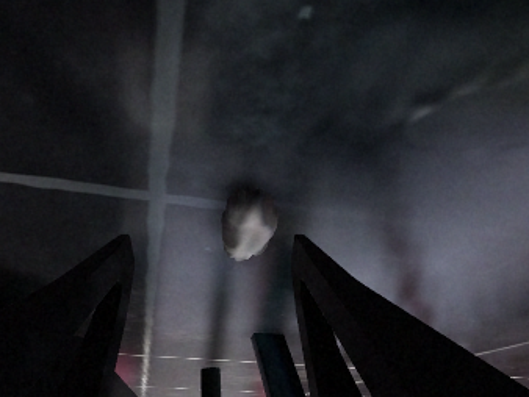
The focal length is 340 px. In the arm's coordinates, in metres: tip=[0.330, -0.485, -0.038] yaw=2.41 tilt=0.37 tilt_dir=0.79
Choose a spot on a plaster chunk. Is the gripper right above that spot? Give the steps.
Plaster chunk: at (248, 233)
Where the gripper would land: (216, 165)
Offset right in the picture ≈ 0.014 m
Offset up in the picture ≈ -0.037 m
Picture right, in the arm's axes = (cos(yaw), sin(yaw)) = (cos(2.41), sin(2.41)) = (-0.744, 0.668)
Picture up, in the arm's axes = (-sin(yaw), cos(yaw)) = (-0.668, -0.744)
Move = offset right * picture right + offset up * picture up = 0.014 * (-0.744, 0.668) + (-0.037) * (-0.668, -0.744) = (0.014, 0.037) m
Target = tip + move = (0.330, -0.485) + (0.014, 0.037) = (0.344, -0.448) m
Distance to move = sqrt(0.014^2 + 0.037^2) = 0.040 m
Lined up (within 0.02 m)? 0.040 >= 0.02, so no
